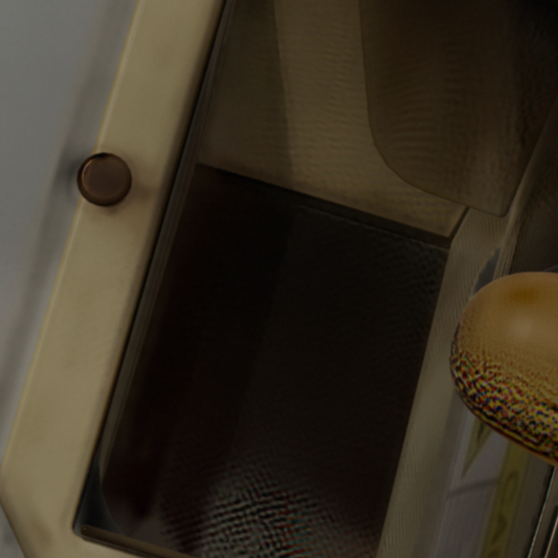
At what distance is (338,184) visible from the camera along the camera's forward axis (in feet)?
1.919

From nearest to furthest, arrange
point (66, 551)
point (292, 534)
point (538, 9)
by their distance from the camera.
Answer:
1. point (538, 9)
2. point (66, 551)
3. point (292, 534)

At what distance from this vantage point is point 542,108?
1.649 feet

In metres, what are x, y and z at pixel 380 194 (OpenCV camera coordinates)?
(0.016, -0.014, 0.585)

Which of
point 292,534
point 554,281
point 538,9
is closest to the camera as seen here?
point 554,281

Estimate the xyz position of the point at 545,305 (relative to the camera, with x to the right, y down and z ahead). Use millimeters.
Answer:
(26, 3, 350)

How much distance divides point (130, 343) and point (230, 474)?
0.046 meters

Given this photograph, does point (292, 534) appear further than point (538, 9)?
Yes

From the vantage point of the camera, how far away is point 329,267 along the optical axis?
589 mm

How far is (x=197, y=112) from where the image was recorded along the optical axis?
0.552m

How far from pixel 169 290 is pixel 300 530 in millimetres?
45

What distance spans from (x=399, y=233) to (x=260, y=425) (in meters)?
0.039

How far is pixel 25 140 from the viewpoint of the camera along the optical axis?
0.544m

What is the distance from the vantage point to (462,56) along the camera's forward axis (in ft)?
1.637

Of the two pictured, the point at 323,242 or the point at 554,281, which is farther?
the point at 323,242

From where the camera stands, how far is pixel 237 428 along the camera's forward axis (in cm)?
58.3

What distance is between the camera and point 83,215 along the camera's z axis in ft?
1.771

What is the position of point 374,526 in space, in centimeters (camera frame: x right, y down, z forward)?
(1.5, 4.0, 58.1)

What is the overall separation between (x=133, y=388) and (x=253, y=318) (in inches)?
0.90

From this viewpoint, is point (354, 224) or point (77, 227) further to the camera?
point (354, 224)

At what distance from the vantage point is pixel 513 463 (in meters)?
0.464

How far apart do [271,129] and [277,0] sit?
0.025m

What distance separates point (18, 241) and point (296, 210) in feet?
0.217
